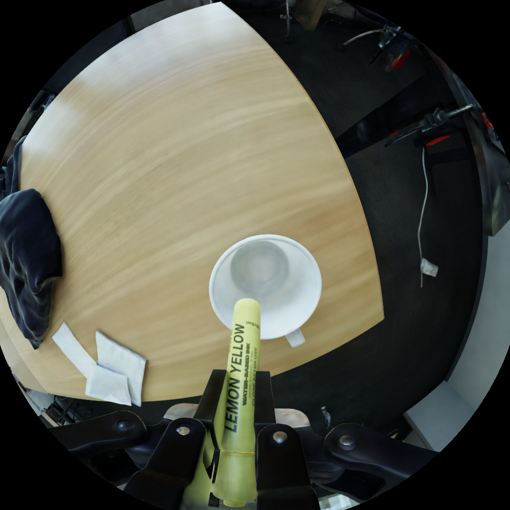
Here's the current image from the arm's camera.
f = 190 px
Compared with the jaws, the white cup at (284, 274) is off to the right.
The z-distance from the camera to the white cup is 22.9cm.
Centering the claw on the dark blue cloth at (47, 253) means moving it 34.7cm to the left and 7.3cm up.
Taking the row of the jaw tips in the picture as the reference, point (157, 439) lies below it.
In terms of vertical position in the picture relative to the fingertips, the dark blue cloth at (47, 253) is further up.
